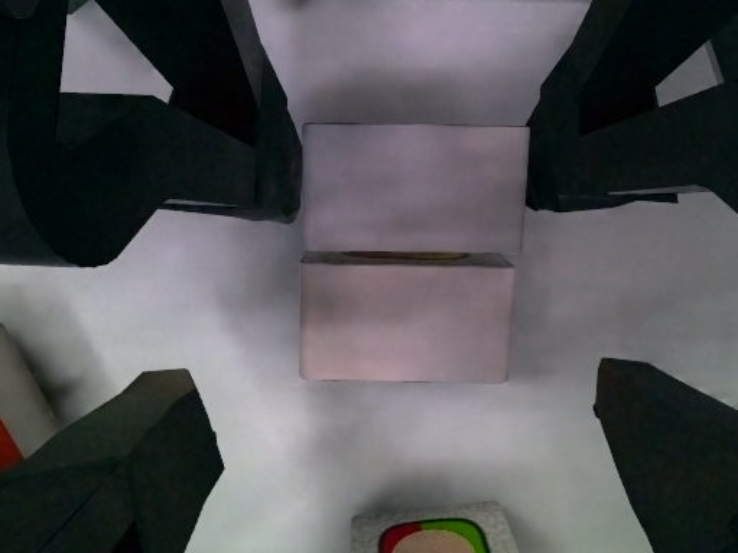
Relative to the camera, pixel (208, 462) sits at a depth of four inches.
Of the two, pixel (270, 133) and pixel (10, 503), the farther is pixel (270, 133).
Of the two, pixel (373, 311) and pixel (330, 15), the farther is pixel (330, 15).
From the camera's viewpoint, the farther of pixel (158, 432) and pixel (513, 520) is pixel (513, 520).
A string stretched from pixel (158, 432) to pixel (270, 133) would measure two inches.
